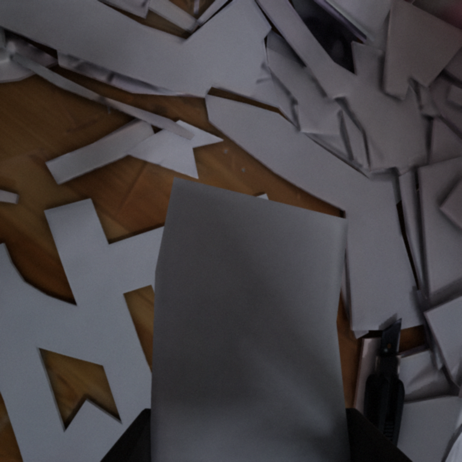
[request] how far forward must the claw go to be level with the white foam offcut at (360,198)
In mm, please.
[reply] Approx. 206 millimetres
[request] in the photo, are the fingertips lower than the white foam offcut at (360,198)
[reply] Yes
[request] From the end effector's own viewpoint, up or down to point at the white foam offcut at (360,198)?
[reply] Up
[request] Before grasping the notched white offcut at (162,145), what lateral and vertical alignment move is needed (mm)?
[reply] 66 millimetres left; 82 millimetres up
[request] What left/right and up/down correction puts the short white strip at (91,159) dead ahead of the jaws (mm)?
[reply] 122 millimetres left; 71 millimetres up
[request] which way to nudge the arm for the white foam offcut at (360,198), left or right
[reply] Right
